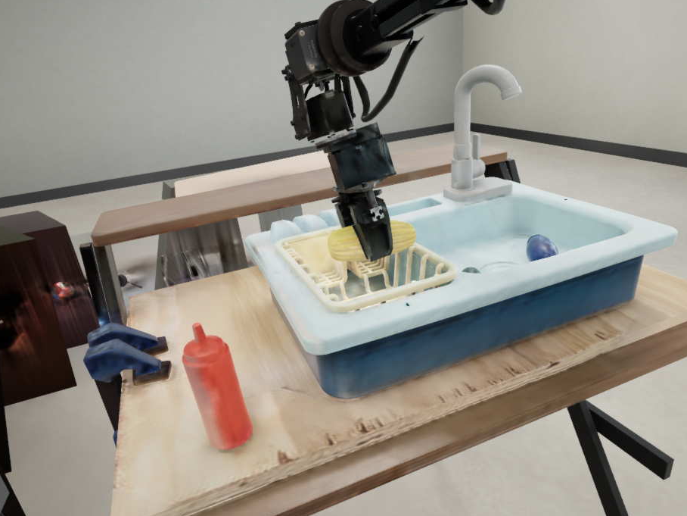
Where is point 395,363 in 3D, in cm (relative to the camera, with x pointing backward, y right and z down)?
(-40.0, 4.5, 9.2)

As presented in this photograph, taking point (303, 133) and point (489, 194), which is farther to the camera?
point (489, 194)

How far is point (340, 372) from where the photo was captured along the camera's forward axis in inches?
15.21

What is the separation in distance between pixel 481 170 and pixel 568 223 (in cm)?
13.4

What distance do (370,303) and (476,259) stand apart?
0.789 ft

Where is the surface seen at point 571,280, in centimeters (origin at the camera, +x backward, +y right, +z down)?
(-44.7, 22.1, 2.2)

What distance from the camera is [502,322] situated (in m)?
0.432

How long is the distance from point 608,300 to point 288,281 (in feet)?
1.089

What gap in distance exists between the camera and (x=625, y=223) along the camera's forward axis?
492mm

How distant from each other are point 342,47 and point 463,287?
0.694ft

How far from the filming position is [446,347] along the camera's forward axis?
417 mm

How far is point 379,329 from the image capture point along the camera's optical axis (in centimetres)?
35.5

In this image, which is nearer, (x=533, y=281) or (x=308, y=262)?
(x=533, y=281)

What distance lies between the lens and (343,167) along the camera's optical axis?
1.328 feet

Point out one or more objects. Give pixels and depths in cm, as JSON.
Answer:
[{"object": "red ketchup bottle", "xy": [205, 385], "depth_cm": 33.3}, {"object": "yellow dish rack", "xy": [298, 248], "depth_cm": 51.1}, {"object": "yellow corn cob", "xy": [342, 245], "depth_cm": 41.6}, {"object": "clamp", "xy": [111, 359], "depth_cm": 43.5}, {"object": "light blue toy sink", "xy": [449, 223], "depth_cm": 59.6}]

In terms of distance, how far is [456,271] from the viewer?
41.2 centimetres

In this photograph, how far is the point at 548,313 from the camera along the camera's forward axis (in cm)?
45.3

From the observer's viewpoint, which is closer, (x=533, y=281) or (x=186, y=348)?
(x=186, y=348)
